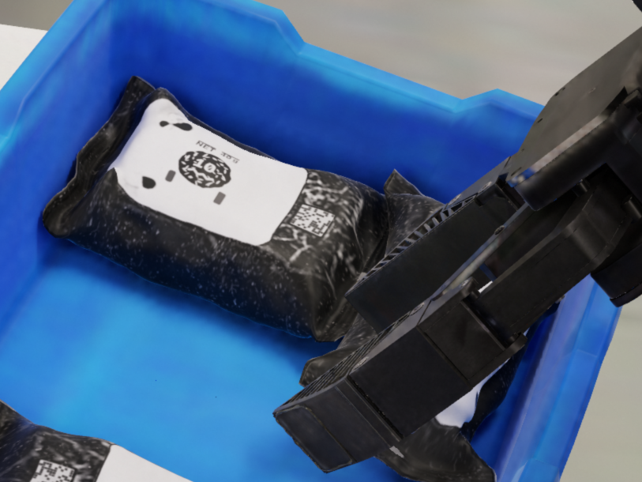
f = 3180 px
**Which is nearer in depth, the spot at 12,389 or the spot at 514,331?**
That's the spot at 514,331.

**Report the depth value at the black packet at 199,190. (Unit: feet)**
Depth: 4.0ft.

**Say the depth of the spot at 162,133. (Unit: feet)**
Approximately 4.0ft.

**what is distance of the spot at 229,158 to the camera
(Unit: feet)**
I'd say 4.0ft.

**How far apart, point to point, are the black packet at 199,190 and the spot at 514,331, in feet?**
Just about 1.0ft.

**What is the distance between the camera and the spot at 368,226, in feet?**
Roughly 4.0ft.

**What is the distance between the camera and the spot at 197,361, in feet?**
About 3.9ft from the camera.

